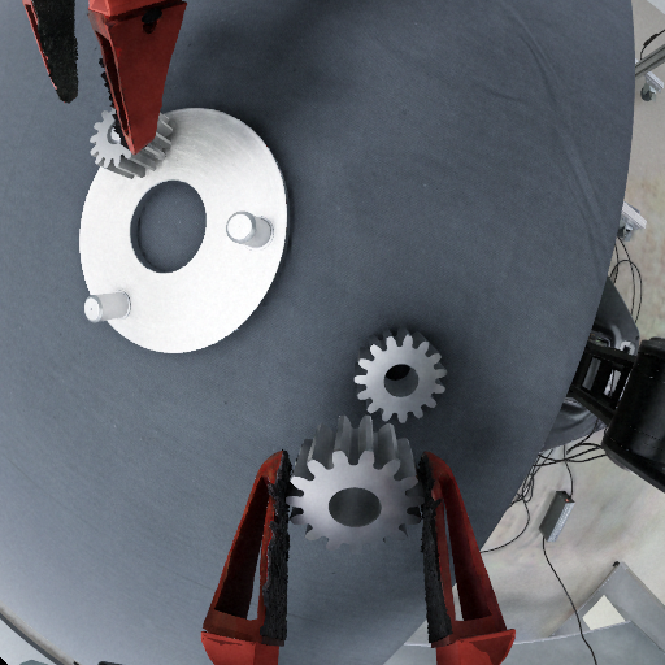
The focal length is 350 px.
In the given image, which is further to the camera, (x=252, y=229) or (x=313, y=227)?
(x=313, y=227)

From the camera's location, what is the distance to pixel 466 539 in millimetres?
78

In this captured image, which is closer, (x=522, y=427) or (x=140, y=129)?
(x=140, y=129)

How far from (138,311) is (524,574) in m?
1.874

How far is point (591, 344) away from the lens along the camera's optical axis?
0.570 meters

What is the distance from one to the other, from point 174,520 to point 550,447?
2.948 ft

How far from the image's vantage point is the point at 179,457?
0.199 m

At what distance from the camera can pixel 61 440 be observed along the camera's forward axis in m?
0.210

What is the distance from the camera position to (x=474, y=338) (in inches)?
6.77

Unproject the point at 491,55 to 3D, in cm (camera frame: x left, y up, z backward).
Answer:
(-9.1, 16.2, -14.3)

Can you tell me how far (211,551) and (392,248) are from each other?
24.0 cm

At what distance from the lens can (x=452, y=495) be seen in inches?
3.75

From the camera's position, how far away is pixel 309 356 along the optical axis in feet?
0.592

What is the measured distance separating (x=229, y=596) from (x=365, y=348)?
12.9 cm

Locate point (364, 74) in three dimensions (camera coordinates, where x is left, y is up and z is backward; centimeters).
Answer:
(-1.5, 14.0, -15.3)

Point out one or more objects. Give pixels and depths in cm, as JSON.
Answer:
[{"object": "silver gear", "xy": [335, 499], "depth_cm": 10.7}, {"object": "silver carrier plate", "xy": [257, 242], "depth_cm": 15.2}]

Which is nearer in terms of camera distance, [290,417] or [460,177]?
[460,177]

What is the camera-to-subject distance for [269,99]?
159 mm
